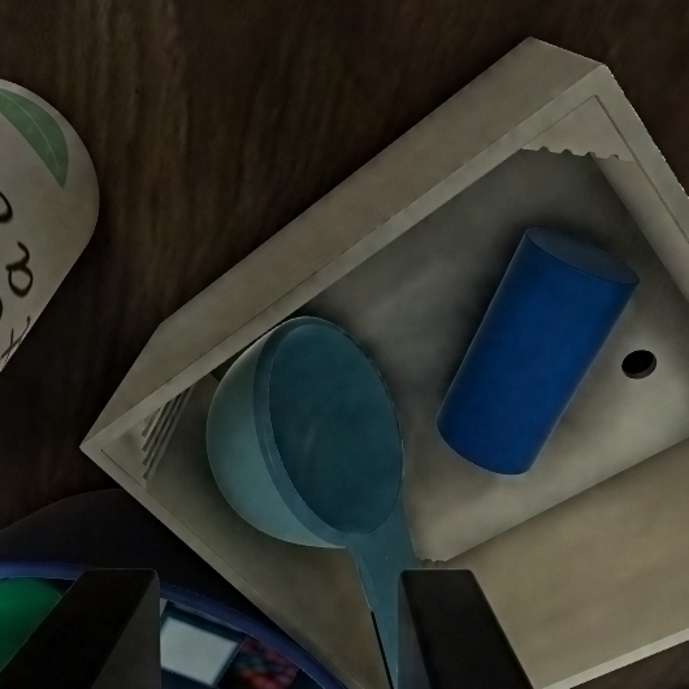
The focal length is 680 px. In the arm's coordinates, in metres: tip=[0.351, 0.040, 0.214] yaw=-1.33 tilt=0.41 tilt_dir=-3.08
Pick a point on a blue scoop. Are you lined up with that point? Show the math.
Blue scoop: at (319, 463)
Spot straight below the gripper: (344, 228)
Error right in the image ≈ -0.007 m
Error up in the image ≈ -0.069 m
Image right, in the arm's axes = (cos(yaw), sin(yaw)) = (cos(-1.33), sin(-1.33)) = (0.238, -0.971)
Image up, in the arm's axes = (-sin(yaw), cos(yaw)) = (0.971, 0.238)
Move = error right × image right + error up × image up = -0.007 × (0.238, -0.971) + (-0.069) × (0.971, 0.238) = (-0.069, -0.010) m
Goal = tip + move = (0.351, 0.040) + (-0.069, -0.010) = (0.282, 0.030) m
Distance to move = √((-0.069)² + (-0.010)²) = 0.070 m
Lined up (within 0.02 m)? 0.070 ≥ 0.02, so no
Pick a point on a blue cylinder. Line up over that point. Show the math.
Blue cylinder: at (544, 336)
Spot straight below the gripper: (344, 228)
Error right in the image ≈ 0.050 m
Error up in the image ≈ -0.016 m
Image right, in the arm's axes = (cos(yaw), sin(yaw)) = (cos(-1.33), sin(-1.33)) = (0.238, -0.971)
Image up, in the arm's axes = (-sin(yaw), cos(yaw)) = (0.971, 0.238)
Move = error right × image right + error up × image up = 0.050 × (0.238, -0.971) + (-0.016) × (0.971, 0.238) = (-0.004, -0.052) m
Goal = tip + move = (0.351, 0.040) + (-0.004, -0.052) = (0.347, -0.012) m
Distance to move = √((-0.004)² + (-0.052)²) = 0.052 m
Lined up to begin with (within 0.02 m)? 0.052 ≥ 0.02, so no
